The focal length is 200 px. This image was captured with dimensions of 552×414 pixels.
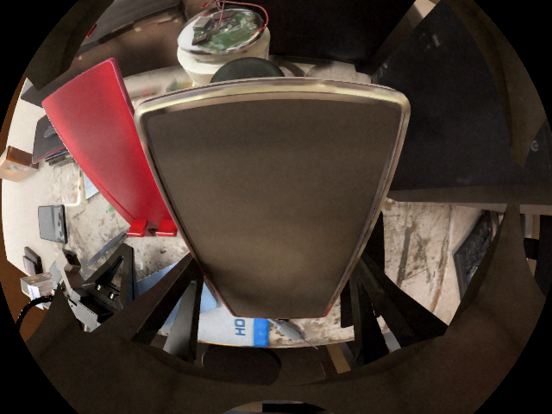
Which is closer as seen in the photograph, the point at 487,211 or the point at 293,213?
the point at 293,213

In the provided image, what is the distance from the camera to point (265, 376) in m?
0.565

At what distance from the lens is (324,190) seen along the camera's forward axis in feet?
0.210

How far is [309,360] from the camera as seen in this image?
1.020 m

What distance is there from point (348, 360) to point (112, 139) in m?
0.539

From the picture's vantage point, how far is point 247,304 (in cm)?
13.4

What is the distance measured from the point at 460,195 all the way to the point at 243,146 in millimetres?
163

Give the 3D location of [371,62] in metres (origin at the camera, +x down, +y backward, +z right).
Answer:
(-0.238, -0.236, 0.157)

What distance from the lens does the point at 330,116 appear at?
0.156 feet

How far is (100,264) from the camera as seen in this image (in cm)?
22.5

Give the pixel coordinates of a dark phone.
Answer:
[295,242]

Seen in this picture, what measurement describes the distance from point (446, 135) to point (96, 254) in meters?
0.460

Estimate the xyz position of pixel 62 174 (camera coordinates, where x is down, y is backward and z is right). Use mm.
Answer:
(-63, -215, -413)

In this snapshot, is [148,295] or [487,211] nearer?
[148,295]

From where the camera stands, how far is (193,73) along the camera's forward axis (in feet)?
0.469

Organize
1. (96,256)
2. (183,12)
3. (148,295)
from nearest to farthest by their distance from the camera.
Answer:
(148,295) < (183,12) < (96,256)

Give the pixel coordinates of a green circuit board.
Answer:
(247, 26)

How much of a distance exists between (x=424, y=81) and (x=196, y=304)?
24.5cm

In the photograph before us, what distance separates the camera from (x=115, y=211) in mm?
225
